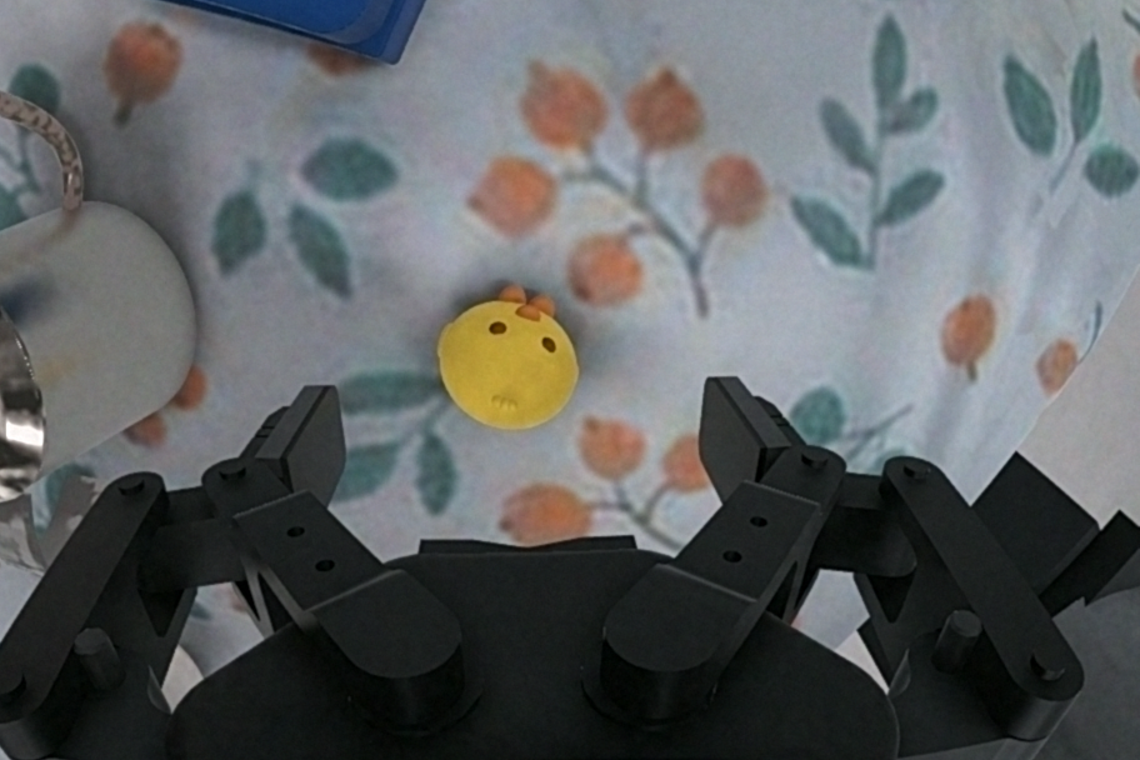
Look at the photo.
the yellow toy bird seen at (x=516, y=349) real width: 34 mm
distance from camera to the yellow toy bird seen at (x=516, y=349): 157 mm
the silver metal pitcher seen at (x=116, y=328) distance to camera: 148 mm
